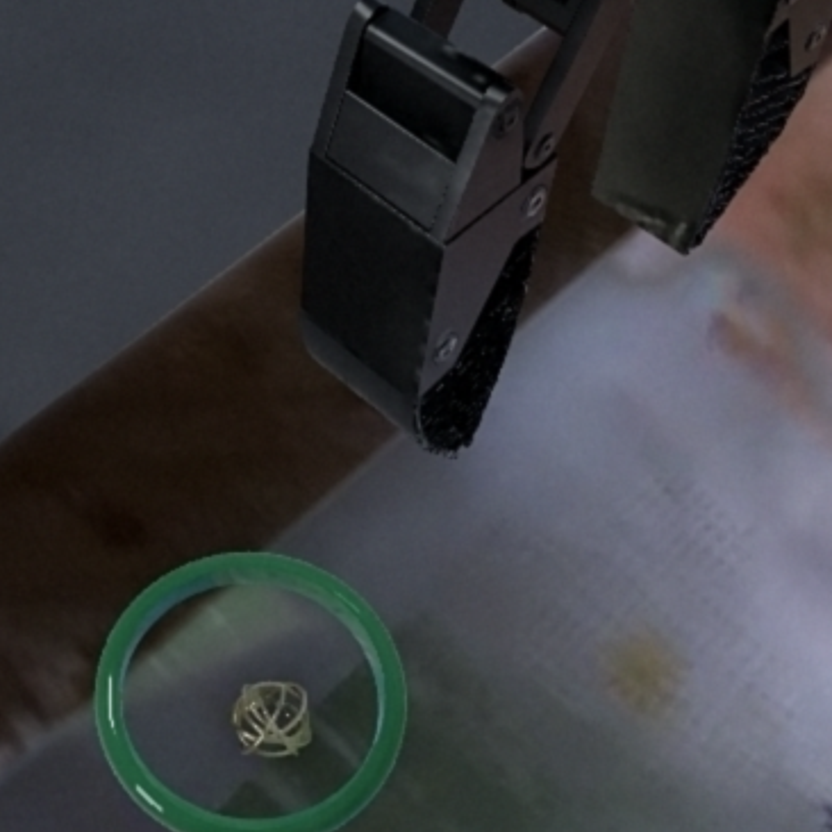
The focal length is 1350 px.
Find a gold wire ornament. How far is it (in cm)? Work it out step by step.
Pixel: (253, 692)
Opposite edges: (230, 719), (308, 719)
Span in the image = 308 - 230 = 78 px
Actual span ≈ 2.0 cm
Depth = focal length * actual span / span in the image = 1350 * 2.0 / 78 = 34.6 cm
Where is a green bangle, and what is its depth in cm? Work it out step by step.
Pixel: (128, 626)
Opposite edges: (95, 702), (406, 702)
Span in the image = 406 - 95 = 311 px
Actual span ≈ 7.6 cm
Depth = focal length * actual span / span in the image = 1350 * 7.6 / 311 = 33.0 cm
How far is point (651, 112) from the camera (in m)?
0.25
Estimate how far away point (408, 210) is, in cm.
18.6
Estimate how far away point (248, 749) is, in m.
0.33
